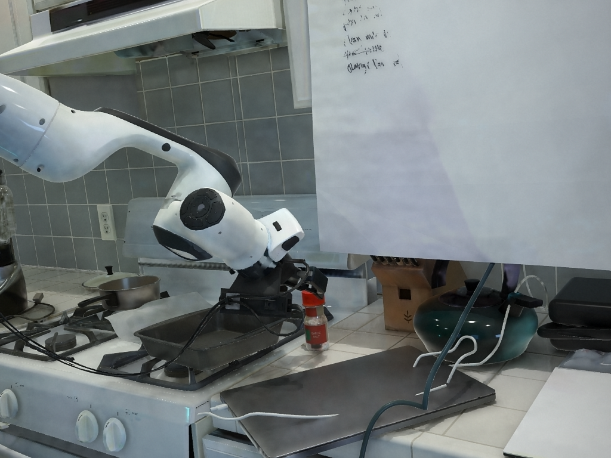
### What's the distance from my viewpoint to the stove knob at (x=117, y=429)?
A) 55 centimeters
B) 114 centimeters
B) 114 centimeters

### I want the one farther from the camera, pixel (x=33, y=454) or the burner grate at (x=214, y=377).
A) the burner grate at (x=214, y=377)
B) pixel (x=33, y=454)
B) pixel (x=33, y=454)

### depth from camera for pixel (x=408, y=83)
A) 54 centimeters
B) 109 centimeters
B) 109 centimeters

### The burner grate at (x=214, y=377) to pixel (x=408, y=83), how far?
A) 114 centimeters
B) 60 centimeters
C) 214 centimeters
B) 60 centimeters

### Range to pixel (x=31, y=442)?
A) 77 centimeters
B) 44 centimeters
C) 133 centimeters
C) 133 centimeters

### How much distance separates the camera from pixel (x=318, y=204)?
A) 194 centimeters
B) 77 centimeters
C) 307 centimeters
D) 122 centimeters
D) 122 centimeters

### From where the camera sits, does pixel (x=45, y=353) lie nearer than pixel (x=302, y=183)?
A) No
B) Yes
B) Yes

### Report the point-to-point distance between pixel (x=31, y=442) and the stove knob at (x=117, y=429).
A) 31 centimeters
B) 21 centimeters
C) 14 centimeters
A) 31 centimeters

